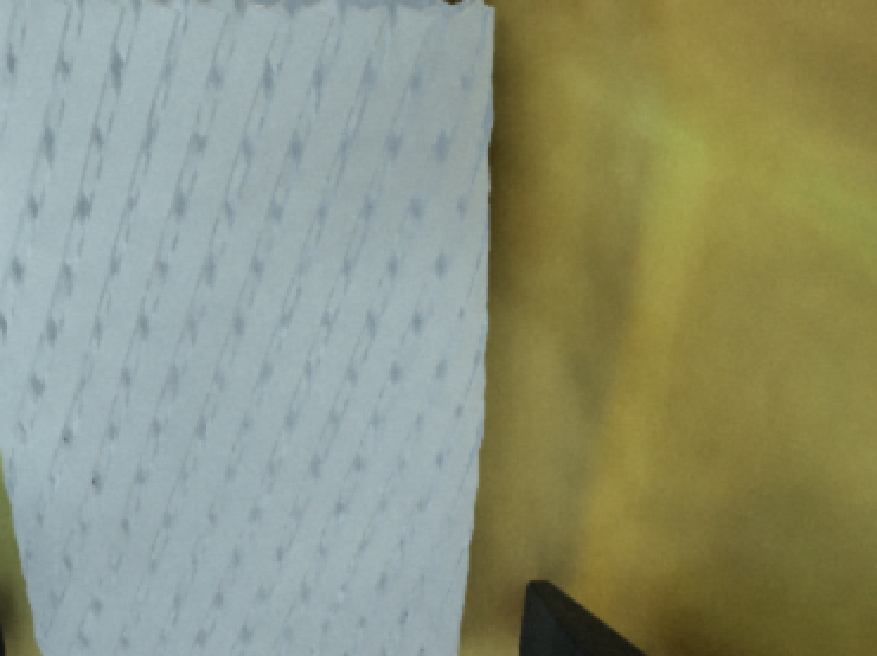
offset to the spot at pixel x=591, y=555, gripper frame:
0.05 m right; 0.01 m up; 0.01 m forward
